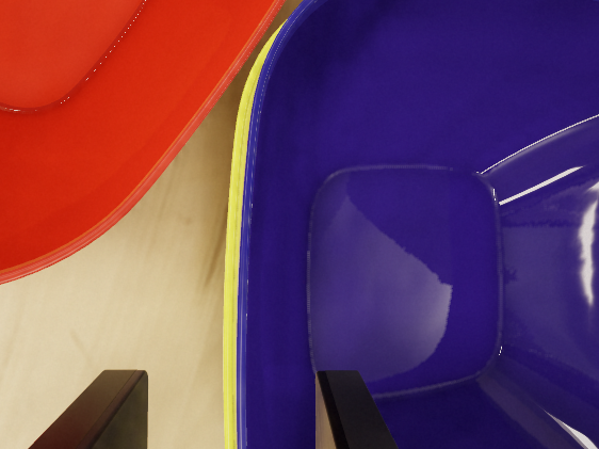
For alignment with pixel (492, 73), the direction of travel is right.
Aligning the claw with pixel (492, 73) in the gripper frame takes 89 millimetres right and 85 millimetres up.
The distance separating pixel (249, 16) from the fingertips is 96 millimetres.
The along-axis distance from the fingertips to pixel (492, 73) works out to 76 millimetres.
